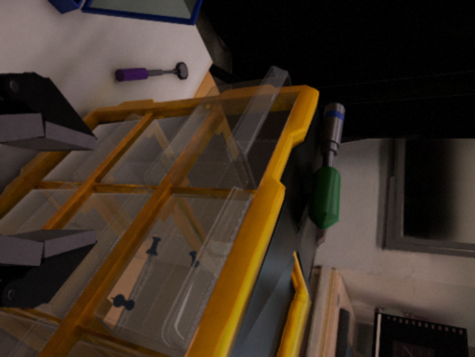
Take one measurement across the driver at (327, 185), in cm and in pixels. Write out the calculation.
True size ≈ 2.5 cm
Edge pixels: (311, 184), (341, 186)
Size in pixels = √((341 - 311)² + (186 - 184)²) = 30 px
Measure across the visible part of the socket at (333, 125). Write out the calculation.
True size ≈ 1.9 cm
Edge pixels: (322, 124), (342, 127)
Size in pixels = √((342 - 322)² + (127 - 124)²) = 20 px
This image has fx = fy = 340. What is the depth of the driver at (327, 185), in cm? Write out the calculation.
Depth = focal length × true size / size in pixels = 340 × 2.5 / 30 = 28.3 cm
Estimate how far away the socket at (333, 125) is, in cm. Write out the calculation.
Depth = focal length × true size / size in pixels = 340 × 1.9 / 20 = 32.3 cm
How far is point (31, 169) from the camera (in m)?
0.378
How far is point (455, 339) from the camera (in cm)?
141.4
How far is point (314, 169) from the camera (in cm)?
32.4
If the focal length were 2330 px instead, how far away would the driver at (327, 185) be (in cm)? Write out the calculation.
Depth = focal length × true size / size in pixels = 2330 × 2.5 / 30 = 194.2 cm
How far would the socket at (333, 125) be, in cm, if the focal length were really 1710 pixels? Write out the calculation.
Depth = focal length × true size / size in pixels = 1710 × 1.9 / 20 = 162.4 cm
